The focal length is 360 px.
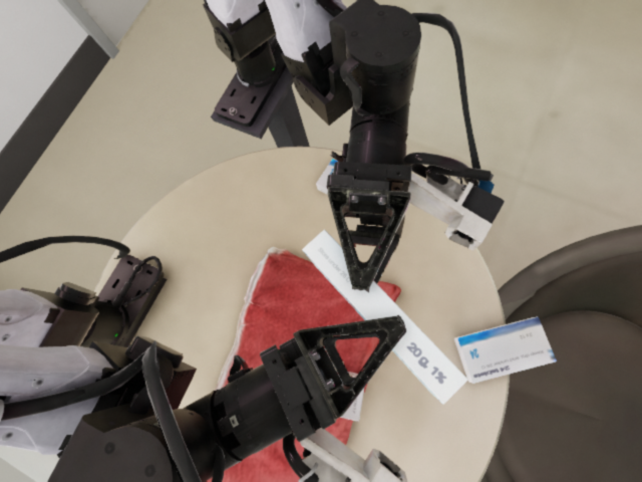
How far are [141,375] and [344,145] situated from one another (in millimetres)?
261

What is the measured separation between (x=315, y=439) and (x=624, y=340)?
758 millimetres

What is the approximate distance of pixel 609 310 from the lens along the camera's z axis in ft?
2.404

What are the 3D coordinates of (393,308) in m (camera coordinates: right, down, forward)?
(0.055, 0.051, 0.269)

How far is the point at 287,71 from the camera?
2.028 ft

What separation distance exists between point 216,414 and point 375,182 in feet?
0.702

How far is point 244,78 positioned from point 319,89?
30.0 centimetres

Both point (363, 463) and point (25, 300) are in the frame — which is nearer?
point (363, 463)

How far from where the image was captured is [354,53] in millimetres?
265

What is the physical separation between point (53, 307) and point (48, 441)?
0.575ft

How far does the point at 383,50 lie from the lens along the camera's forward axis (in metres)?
0.262

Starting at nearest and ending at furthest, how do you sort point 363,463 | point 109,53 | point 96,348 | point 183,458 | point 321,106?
point 183,458 → point 363,463 → point 96,348 → point 321,106 → point 109,53

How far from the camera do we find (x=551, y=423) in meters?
0.692

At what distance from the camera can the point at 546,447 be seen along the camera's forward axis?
682mm

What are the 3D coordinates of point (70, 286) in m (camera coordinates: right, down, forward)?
(-0.280, 0.051, 0.419)

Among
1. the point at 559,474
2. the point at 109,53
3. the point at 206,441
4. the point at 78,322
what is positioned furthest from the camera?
the point at 109,53

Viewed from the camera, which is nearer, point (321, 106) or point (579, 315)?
point (321, 106)

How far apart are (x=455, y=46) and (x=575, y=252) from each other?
0.633m

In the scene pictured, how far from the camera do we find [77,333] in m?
0.410

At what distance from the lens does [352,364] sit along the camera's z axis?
1.515ft

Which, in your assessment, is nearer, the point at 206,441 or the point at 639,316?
the point at 206,441

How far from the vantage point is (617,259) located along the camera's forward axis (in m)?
0.699

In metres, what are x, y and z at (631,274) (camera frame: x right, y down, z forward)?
(0.625, 0.067, 0.693)
